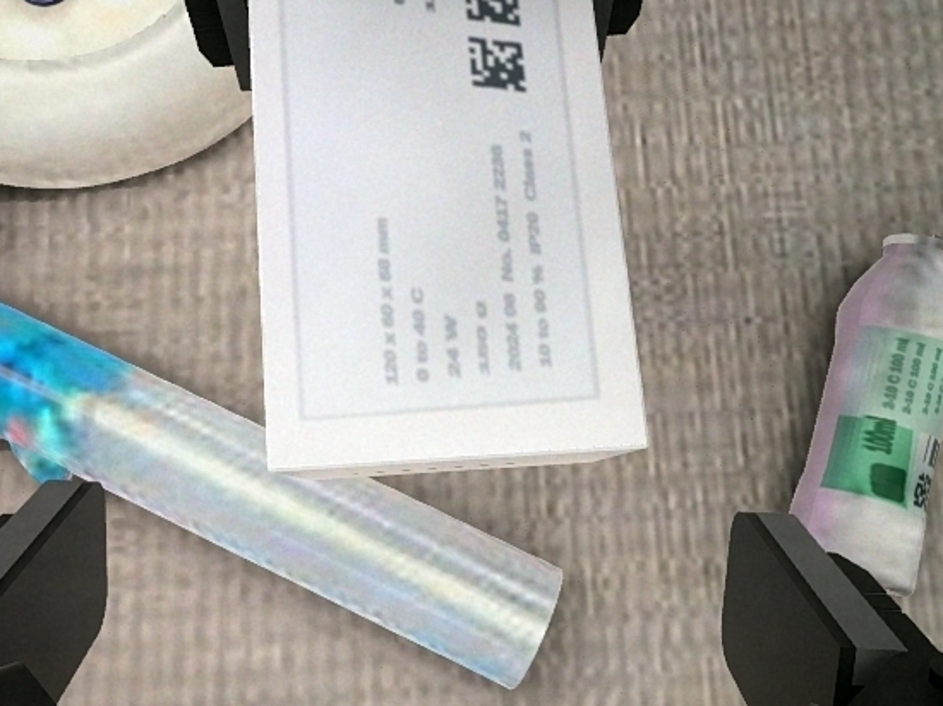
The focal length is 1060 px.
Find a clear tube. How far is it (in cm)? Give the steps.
Position in the image: (83, 432)
Edge pixels: (119, 495), (171, 383)
Apparent size = √((171 − 119)² + (495 − 383)²) = 123 px
True size ≈ 4.1 cm
Depth = focal length × true size / apparent size = 1060 × 4.1 / 123 = 35.3 cm
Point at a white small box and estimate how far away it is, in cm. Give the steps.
Position in the image: (376, 149)
Edge pixels: (255, 182), (613, 168)
Apparent size = √((613 − 255)² + (182 − 168)²) = 358 px
True size ≈ 6.1 cm
Depth = focal length × true size / apparent size = 1060 × 6.1 / 358 = 18.1 cm
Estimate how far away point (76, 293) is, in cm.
40.5
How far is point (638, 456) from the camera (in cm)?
38.4
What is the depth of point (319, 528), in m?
0.34
